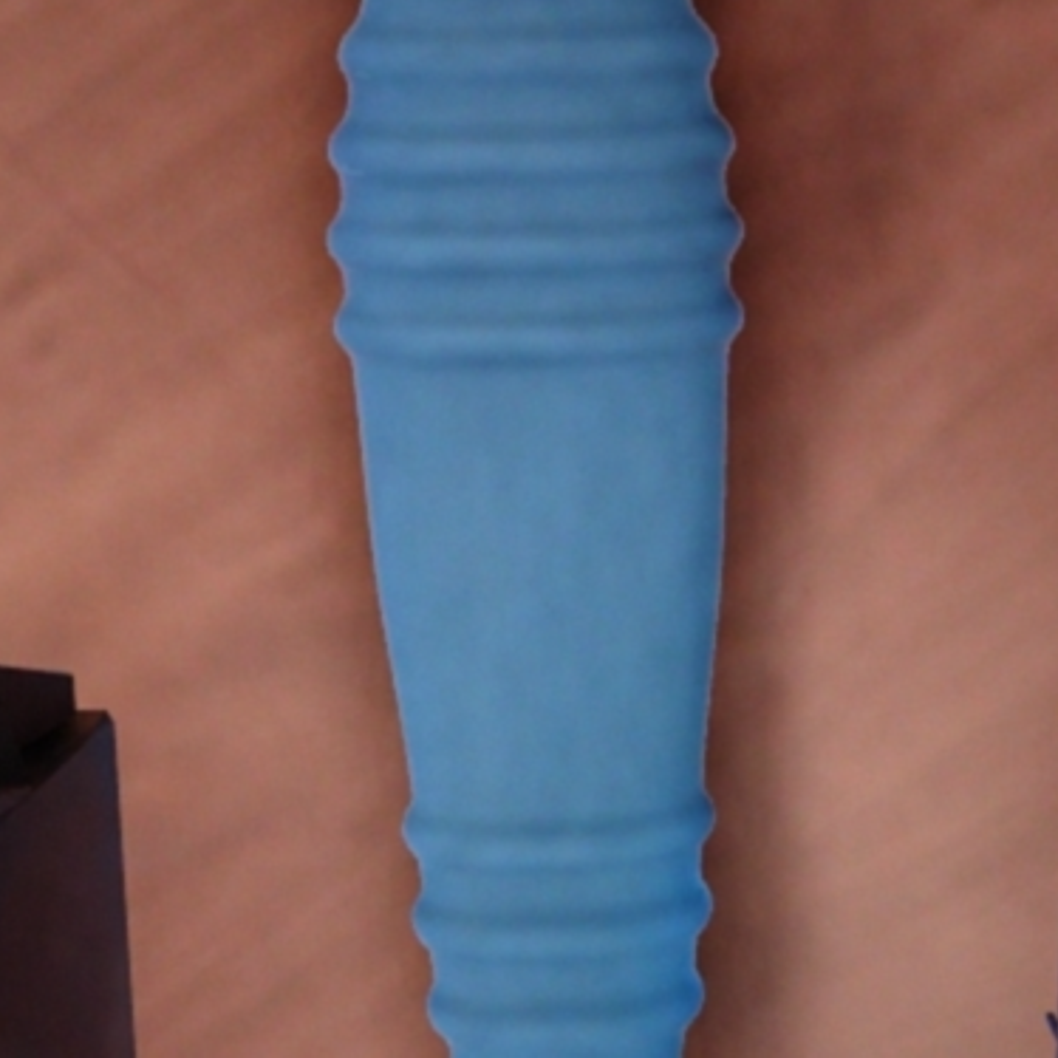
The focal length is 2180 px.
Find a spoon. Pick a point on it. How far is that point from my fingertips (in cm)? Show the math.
Where the fingertips would meet: pixel (608, 982), depth: about 9.1 cm
Spoon: pixel (547, 456), depth: about 12.8 cm
Forward = object depth - fingertip depth = 12.8 - 9.1 = 3.7 cm
Right of the fingertips: about -0.6 cm
Down from the fingertips: about -2.3 cm
Total distance = sqrt(forward^2 + right^2 + down^2) = sqrt(3.7^2 + (-0.6)^2 + (-2.3)^2) = 4.4 cm
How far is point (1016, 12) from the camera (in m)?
0.134
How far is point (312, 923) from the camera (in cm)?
14.6
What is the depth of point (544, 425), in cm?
12.7
